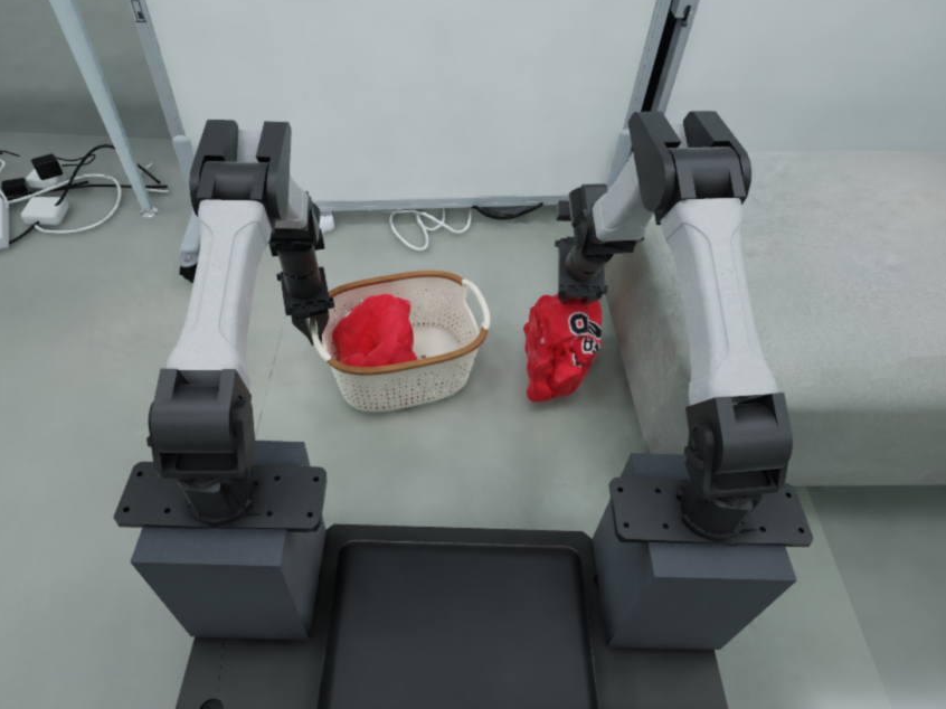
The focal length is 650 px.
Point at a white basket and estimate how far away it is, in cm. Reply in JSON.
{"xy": [454, 365], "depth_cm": 114.1}
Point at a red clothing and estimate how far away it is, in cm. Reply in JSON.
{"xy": [551, 330], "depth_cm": 111.5}
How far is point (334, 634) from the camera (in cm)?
71.2
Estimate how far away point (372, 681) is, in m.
0.681
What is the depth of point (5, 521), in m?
1.029
